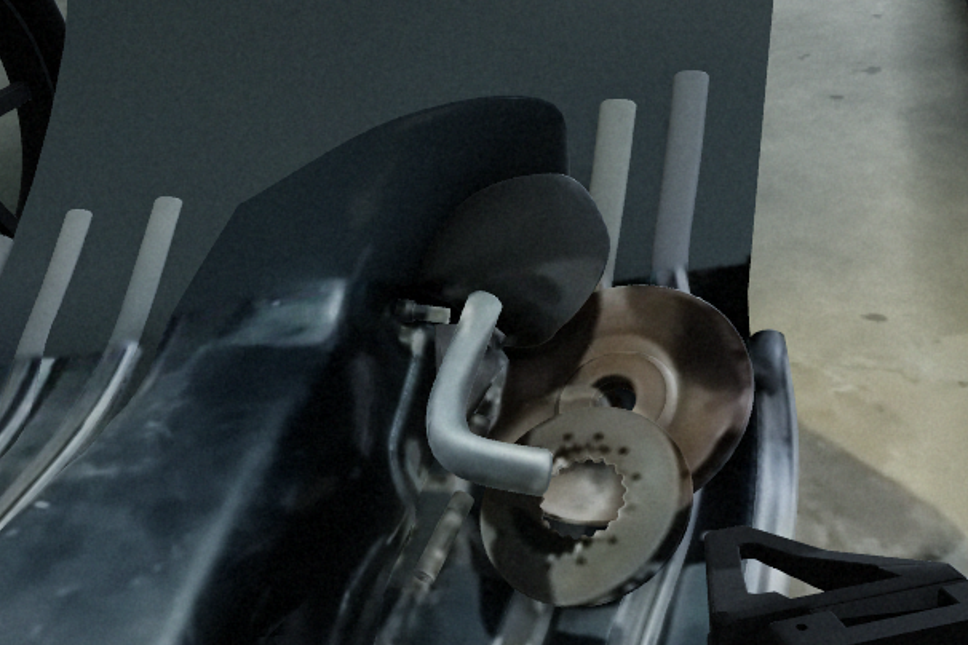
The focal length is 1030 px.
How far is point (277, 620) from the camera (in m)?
0.387
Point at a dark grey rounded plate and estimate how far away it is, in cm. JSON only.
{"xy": [524, 229], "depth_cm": 45.7}
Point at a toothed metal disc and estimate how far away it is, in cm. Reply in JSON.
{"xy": [515, 535], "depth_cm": 43.6}
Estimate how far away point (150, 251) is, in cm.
58.6
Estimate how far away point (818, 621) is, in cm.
23.4
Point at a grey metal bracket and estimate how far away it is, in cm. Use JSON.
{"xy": [472, 347], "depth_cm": 41.2}
